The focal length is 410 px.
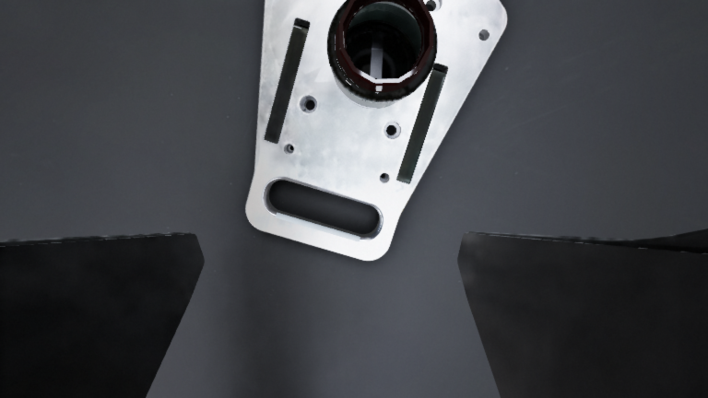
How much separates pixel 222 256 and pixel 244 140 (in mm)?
106

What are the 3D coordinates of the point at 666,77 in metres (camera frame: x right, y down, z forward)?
(0.261, -0.101, 0.338)

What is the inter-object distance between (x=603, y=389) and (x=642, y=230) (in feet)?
1.246

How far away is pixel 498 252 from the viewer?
3.41 inches

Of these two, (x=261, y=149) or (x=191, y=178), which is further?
(x=191, y=178)

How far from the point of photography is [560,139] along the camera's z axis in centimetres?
34.6

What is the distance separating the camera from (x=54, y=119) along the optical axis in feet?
1.117

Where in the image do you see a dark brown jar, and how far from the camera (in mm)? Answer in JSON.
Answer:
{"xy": [371, 60], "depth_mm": 313}

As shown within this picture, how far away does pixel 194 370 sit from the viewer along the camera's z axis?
0.381 m

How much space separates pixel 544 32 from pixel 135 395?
0.364m

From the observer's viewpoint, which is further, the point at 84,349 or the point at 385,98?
the point at 385,98

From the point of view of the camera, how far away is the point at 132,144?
344 mm

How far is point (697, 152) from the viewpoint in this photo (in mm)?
349

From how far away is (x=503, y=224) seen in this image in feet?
1.177

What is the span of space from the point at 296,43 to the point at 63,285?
0.282m

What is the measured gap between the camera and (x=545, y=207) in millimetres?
356

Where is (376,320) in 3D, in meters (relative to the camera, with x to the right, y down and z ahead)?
(0.021, 0.112, 0.374)

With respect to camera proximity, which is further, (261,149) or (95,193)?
(95,193)
